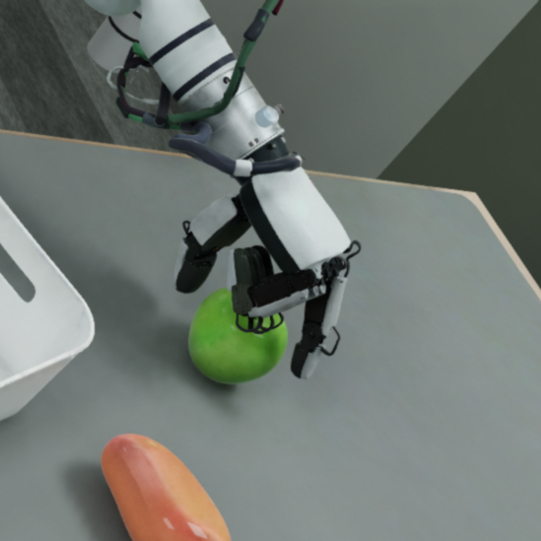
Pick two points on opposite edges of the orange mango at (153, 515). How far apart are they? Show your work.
Actual span ≈ 6.4 cm
Edge pixels: (128, 533), (200, 485)
Span in the image = √((200 − 128)² + (533 − 485)²) = 87 px
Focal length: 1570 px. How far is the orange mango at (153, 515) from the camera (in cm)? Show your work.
Depth = focal length × actual span ÷ span in the image = 1570 × 6.4 ÷ 87 = 115.5 cm
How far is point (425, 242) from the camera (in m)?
1.74
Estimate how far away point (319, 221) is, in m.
1.21
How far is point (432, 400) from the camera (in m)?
1.53
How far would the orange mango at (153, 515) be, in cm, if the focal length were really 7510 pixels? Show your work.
Depth = focal length × actual span ÷ span in the image = 7510 × 6.4 ÷ 87 = 552.5 cm
